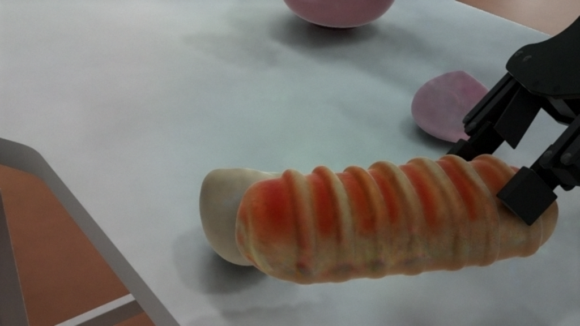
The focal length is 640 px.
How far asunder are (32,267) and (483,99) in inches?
51.34

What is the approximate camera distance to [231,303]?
1.121 feet

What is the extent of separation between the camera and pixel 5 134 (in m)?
0.47

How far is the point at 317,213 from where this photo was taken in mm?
263

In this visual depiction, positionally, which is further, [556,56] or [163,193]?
[163,193]

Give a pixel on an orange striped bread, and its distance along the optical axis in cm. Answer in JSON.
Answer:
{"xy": [439, 204], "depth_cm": 27.3}

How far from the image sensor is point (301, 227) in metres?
0.26

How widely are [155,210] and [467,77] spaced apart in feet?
0.86

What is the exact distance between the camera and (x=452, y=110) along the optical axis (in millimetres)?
488

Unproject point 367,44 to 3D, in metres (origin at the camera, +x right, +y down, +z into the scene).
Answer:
(0.083, -0.126, 0.678)

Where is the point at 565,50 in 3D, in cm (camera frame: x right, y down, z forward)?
(13.1, -5.4, 30.3)

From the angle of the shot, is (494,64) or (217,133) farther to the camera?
(494,64)

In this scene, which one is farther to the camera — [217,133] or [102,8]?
[102,8]

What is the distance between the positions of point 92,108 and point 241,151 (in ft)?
0.45

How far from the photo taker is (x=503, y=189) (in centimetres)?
27.4

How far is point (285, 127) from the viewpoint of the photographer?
511 mm

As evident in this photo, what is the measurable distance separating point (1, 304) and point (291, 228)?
83.7cm

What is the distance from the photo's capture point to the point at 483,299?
1.172 ft
